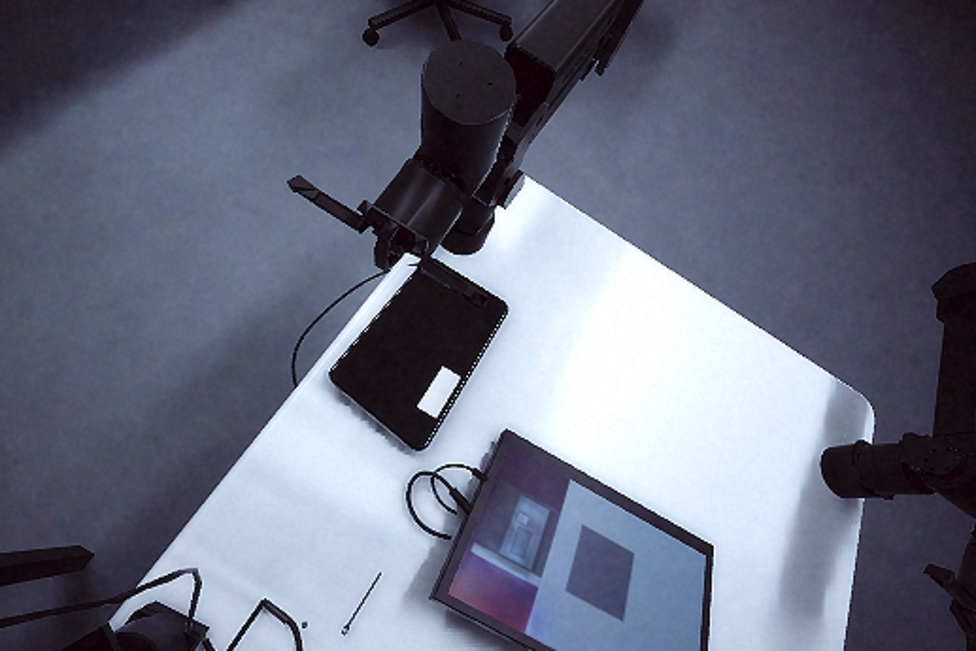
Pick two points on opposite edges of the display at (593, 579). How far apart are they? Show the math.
Real size ≈ 27.3 cm
Endpoints: (468, 514), (707, 639)
Size in the image = √((707 - 468)² + (639 - 514)²) = 270 px
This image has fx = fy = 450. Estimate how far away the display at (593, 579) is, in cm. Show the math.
Distance from the camera = focal length · real size / size in the image = 450 · 27.3 / 270 = 45.5 cm
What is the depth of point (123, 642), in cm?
30.6
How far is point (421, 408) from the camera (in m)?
0.47
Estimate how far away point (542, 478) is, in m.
0.48
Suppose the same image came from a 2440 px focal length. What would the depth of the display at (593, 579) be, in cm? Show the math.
Distance from the camera = focal length · real size / size in the image = 2440 · 27.3 / 270 = 246.7 cm
